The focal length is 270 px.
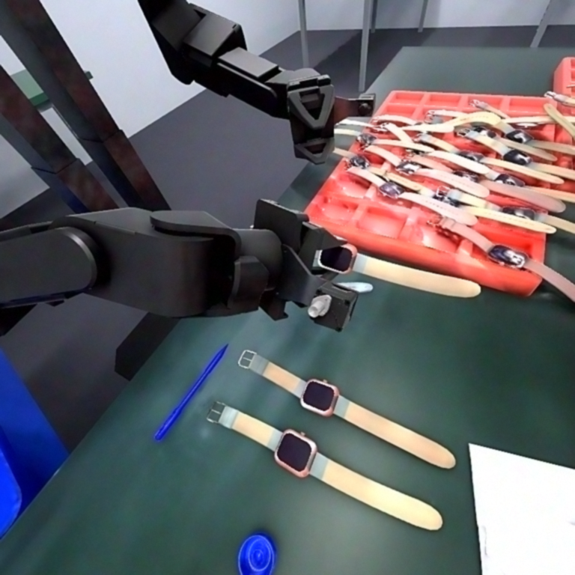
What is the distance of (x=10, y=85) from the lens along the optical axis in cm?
34.7

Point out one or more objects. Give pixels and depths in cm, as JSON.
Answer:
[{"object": "white paper sheet", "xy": [535, 491], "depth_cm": 25.3}, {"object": "pink watch", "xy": [520, 258], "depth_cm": 36.3}, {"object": "cream watch", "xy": [348, 255], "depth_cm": 29.9}, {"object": "blue bottle cap", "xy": [260, 556], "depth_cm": 25.4}]

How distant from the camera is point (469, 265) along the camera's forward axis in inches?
14.75

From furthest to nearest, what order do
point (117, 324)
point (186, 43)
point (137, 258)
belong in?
point (117, 324) → point (186, 43) → point (137, 258)

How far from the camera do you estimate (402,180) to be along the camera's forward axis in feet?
1.578

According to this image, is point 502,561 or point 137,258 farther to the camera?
point 502,561

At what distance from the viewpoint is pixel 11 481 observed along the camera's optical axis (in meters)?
0.332

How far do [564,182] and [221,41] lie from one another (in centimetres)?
65.1

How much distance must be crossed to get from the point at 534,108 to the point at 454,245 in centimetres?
48.2

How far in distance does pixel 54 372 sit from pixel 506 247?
1.739 m

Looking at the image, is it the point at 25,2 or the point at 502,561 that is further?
the point at 25,2

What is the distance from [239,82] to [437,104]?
1.631 feet

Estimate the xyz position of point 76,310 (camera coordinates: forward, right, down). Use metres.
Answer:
(1.476, -1.164, 0.126)

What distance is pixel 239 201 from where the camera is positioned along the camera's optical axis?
72.03 inches

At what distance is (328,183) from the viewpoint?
20.68 inches

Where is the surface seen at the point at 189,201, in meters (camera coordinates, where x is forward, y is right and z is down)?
(1.915, -0.706, -0.614)

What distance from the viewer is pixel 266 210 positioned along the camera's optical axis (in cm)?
24.5

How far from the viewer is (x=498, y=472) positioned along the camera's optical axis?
10.39 inches
